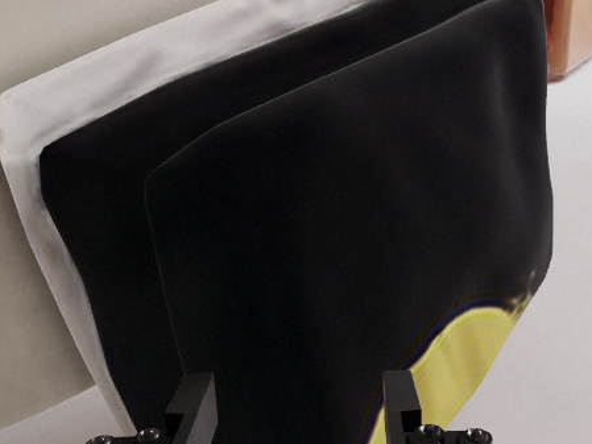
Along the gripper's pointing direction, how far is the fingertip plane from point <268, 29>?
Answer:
Point <268, 29> is 0.110 m ahead.
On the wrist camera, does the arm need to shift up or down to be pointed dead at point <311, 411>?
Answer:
Go down.
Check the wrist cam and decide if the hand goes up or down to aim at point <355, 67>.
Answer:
Shift up, then it points at point <355, 67>.
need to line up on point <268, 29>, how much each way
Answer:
Jog 0.018 m to the left and 0.096 m up.
